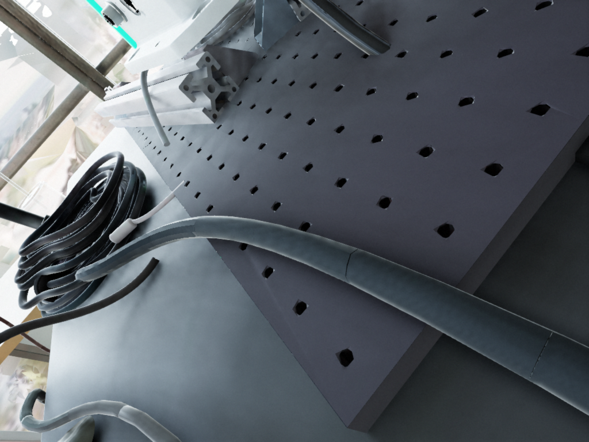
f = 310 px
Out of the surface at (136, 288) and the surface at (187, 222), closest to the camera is the surface at (187, 222).
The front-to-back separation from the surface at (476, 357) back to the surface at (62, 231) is 0.159 m.
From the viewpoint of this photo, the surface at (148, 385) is 0.159 m away.
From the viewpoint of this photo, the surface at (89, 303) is 0.250 m away.
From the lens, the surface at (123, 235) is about 0.242 m away.
